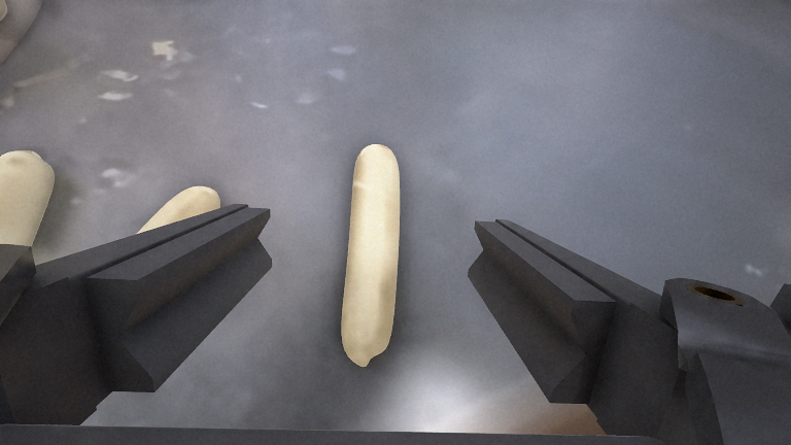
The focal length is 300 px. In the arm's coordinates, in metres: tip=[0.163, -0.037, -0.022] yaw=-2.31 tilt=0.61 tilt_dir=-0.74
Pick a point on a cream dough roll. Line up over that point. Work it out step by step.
Cream dough roll: at (364, 319)
Where the gripper would land: (373, 255)
Gap right in the image: about -0.002 m
Gap up in the image: about -0.030 m
Image right, in the arm's axes = (cos(yaw), sin(yaw)) = (cos(-2.31), sin(-2.31)) = (-0.674, -0.739)
Image up, in the arm's axes = (-sin(yaw), cos(yaw)) = (0.739, -0.674)
Move = gap right * image right + gap up * image up = -0.002 * (-0.674, -0.739) + (-0.030) * (0.739, -0.674) = (-0.021, 0.022) m
Target = tip + move = (0.163, -0.037) + (-0.021, 0.022) = (0.142, -0.015) m
Length of the move = sqrt((-0.021)^2 + 0.022^2) = 0.030 m
Already lined up (within 0.02 m)? 0.030 >= 0.02, so no
